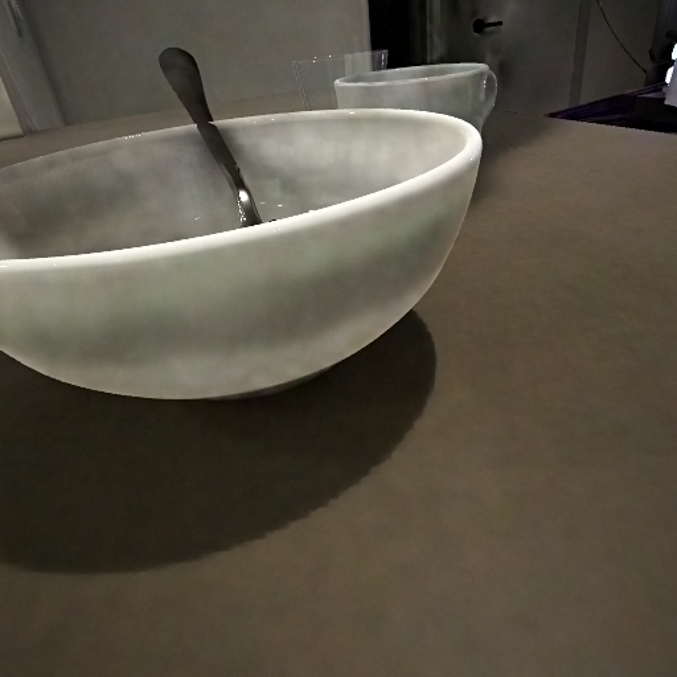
> Give the depth of the spoon near (180, 76) relative to the camera.
24.7 cm
> Give the depth of the spot at (570, 393) relative to the camera.
15.6 cm
> Give the depth of the spot at (477, 524) relative to the camera.
12.0 cm
> Give the depth of the spot at (255, 90) relative to the camera.
166.2 cm
> Give the depth of the spot at (202, 61) relative to the camera.
157.2 cm
> Give the depth of the spot at (179, 479) relative to the camera.
14.2 cm
> Quick one: depth of the spot at (242, 574)?
11.5 cm
> What's the range from the camera to the spot at (113, 299)?
9.6 cm
